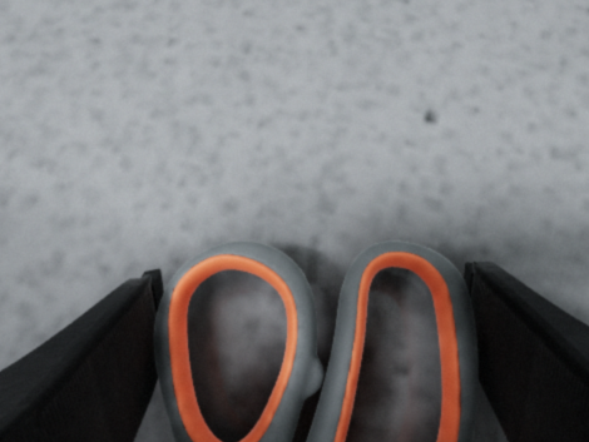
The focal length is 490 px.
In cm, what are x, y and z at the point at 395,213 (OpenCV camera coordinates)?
(3.1, -0.2, 14.6)

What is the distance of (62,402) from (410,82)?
13.2cm

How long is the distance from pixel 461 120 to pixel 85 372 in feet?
0.41

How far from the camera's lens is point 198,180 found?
0.15 m

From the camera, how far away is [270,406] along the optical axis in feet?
0.36

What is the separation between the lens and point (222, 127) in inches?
6.13

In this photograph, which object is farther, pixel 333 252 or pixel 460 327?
pixel 333 252

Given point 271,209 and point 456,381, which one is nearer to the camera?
point 456,381

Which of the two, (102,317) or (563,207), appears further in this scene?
(563,207)

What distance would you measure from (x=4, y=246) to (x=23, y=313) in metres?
0.02

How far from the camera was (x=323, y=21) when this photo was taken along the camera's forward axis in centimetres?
16.6

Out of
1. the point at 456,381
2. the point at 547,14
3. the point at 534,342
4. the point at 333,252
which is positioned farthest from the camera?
the point at 547,14

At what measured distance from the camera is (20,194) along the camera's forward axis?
0.15 m

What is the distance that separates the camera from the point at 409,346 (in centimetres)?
13.5

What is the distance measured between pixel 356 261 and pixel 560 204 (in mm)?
73

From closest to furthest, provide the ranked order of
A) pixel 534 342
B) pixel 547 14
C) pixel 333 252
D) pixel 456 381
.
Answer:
pixel 534 342, pixel 456 381, pixel 333 252, pixel 547 14

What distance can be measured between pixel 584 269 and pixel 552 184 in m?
0.03

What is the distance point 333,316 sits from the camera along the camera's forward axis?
0.14m

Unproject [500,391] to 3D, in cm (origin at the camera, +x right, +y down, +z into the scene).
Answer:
(4.3, 3.6, 10.3)

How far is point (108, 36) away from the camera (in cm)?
16.7

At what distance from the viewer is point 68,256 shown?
146 mm

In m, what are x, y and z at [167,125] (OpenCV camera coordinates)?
(-0.041, -0.031, 0.156)

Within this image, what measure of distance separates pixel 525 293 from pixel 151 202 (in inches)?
4.17
